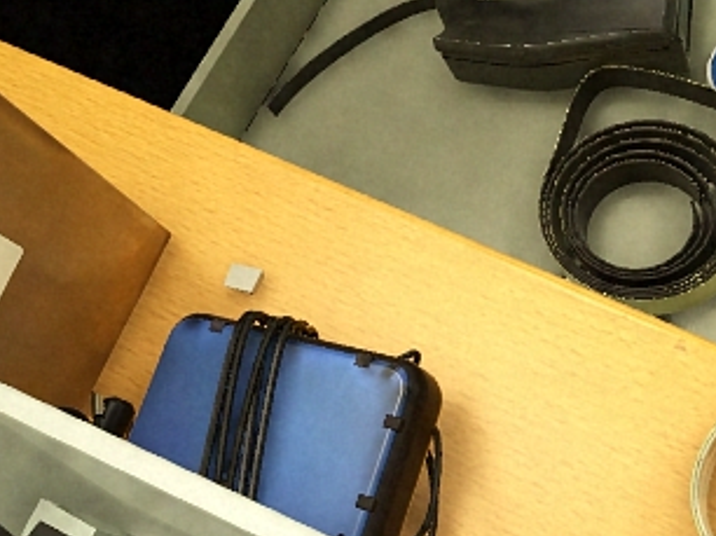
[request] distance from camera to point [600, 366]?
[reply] 0.508 m
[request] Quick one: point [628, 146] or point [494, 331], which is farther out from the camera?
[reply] point [628, 146]
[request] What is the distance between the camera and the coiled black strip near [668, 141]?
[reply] 0.677 m
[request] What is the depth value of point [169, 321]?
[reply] 0.600 m
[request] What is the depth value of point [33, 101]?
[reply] 0.689 m
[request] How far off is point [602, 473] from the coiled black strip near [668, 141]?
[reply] 0.253 m
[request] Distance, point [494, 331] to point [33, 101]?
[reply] 0.303 m
